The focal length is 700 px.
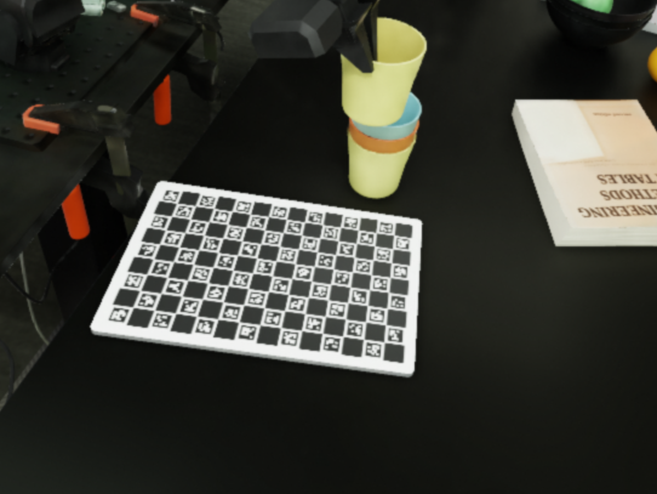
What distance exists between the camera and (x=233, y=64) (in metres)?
2.222

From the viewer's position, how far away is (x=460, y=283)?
2.475 feet

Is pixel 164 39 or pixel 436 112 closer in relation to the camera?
pixel 164 39

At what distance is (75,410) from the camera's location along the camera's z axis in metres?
0.638

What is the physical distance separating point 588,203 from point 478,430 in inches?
12.36

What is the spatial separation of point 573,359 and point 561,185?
0.739 ft

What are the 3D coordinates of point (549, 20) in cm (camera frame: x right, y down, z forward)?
(38.1, -39.0, 114.6)

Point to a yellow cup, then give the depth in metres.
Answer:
(409, 46), 0.647 metres

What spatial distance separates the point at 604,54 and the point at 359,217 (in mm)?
581

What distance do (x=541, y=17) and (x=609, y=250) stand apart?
53.1cm

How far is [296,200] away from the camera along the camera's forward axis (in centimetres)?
81.7

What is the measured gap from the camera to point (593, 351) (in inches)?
27.89

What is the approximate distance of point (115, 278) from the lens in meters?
0.720

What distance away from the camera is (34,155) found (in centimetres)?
72.1

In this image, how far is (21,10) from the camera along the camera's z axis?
2.304 ft

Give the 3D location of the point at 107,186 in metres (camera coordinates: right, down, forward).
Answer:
(-0.237, -0.068, 0.791)

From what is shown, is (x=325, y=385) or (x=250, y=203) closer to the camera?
(x=325, y=385)

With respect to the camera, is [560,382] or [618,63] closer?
[560,382]
